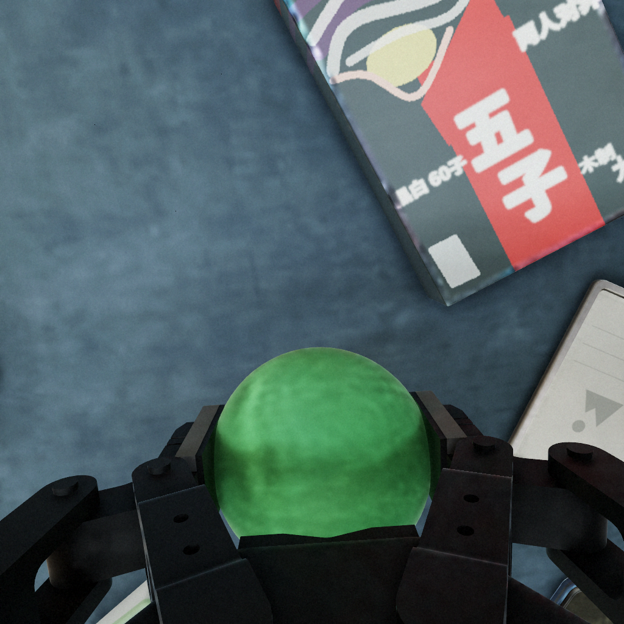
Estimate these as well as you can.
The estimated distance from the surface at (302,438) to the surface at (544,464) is 5 cm.
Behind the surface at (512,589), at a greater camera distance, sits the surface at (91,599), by 3 cm.
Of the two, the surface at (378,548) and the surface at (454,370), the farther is the surface at (454,370).
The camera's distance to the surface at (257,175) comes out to 19 cm.
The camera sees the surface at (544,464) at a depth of 11 cm.
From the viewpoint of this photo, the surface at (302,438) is 11 cm away.
